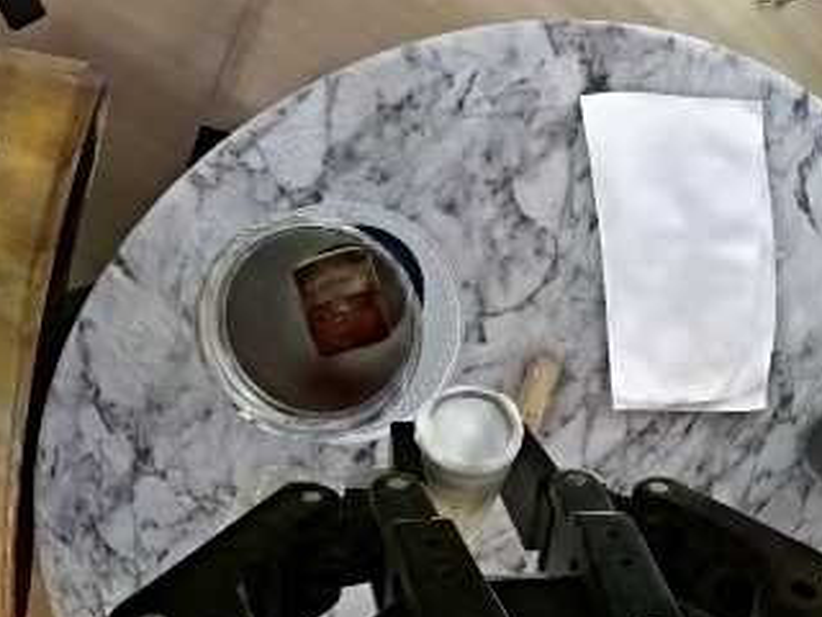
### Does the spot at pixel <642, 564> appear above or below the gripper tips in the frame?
below

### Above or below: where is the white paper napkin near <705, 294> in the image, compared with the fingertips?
above

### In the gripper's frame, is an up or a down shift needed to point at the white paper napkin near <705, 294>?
up

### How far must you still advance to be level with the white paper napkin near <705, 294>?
223 millimeters

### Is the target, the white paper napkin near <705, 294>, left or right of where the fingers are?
right

